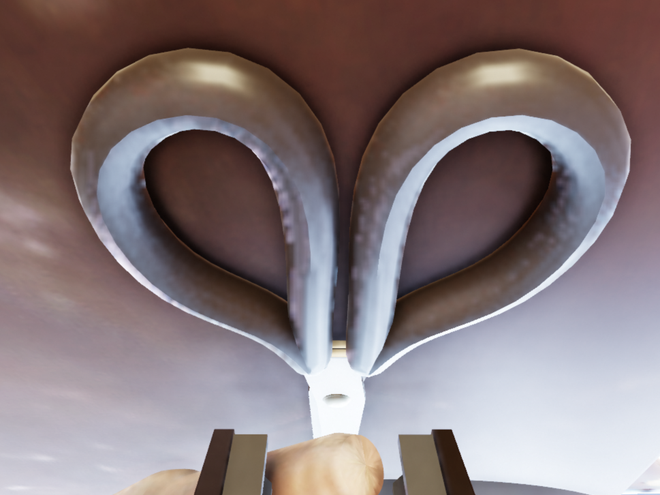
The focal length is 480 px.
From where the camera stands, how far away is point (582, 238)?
0.219 feet

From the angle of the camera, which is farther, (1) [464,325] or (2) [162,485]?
(2) [162,485]

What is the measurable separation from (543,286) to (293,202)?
1.69 inches

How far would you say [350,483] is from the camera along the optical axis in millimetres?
109

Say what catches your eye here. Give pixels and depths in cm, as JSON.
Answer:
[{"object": "scissors", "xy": [460, 298], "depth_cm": 8.3}]

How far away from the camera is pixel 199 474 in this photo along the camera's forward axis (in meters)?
0.156

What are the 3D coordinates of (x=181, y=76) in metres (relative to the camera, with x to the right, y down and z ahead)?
(-0.016, -0.018, 0.049)

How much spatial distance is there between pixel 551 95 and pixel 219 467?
0.299ft

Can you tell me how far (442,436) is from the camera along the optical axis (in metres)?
0.107

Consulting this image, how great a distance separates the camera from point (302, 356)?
0.313ft

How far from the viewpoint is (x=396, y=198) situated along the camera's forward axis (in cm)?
6.0

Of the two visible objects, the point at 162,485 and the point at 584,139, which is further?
the point at 162,485

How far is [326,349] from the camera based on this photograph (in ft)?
0.311

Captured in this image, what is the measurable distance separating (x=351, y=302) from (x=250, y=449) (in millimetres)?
45

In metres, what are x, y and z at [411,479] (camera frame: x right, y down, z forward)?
(0.016, 0.047, 0.099)

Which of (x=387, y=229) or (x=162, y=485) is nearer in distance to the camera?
(x=387, y=229)

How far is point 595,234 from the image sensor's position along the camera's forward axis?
0.067 meters
